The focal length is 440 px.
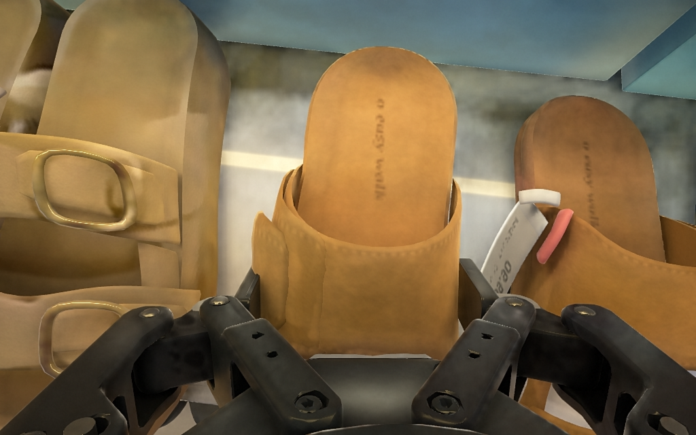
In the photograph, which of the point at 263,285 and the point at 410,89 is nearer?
the point at 263,285

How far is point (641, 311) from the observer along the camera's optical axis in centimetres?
16.2

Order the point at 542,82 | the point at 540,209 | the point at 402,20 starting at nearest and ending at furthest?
the point at 540,209, the point at 402,20, the point at 542,82

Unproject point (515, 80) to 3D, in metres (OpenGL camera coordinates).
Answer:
(0.106, 0.087, -0.275)

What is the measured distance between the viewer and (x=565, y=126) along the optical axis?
0.244m

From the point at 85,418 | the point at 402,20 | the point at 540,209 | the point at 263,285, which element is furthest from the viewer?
the point at 402,20

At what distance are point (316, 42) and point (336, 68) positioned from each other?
0.241 ft

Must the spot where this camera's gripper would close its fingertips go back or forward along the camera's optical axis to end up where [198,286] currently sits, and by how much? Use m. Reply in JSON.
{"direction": "forward", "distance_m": 0.029}

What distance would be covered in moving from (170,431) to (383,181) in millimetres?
1060

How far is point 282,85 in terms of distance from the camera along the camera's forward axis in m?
0.274

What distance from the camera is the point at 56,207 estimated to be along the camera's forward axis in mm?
160

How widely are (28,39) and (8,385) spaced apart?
17.1 cm

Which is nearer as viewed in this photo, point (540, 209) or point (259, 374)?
point (259, 374)

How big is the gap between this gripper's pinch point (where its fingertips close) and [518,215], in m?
0.081

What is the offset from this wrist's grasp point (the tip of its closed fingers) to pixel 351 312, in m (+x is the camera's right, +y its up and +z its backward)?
(-0.005, -0.005, 0.049)

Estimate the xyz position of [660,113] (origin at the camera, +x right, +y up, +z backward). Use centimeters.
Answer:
(19.3, 6.4, -26.9)

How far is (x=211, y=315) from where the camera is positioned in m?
0.121

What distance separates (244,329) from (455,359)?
0.050m

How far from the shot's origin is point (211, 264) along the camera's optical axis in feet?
0.737

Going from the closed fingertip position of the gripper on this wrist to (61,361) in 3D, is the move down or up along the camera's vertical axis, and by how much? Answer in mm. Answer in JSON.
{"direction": "down", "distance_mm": 33}

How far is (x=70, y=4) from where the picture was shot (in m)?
0.281

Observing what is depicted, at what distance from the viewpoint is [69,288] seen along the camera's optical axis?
0.680 feet

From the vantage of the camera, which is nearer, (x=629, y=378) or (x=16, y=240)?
(x=629, y=378)

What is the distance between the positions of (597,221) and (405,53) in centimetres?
13.4

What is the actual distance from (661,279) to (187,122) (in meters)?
0.214

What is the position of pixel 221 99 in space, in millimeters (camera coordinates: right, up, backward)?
(-72, 67, -248)

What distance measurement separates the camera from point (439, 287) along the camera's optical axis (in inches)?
5.51
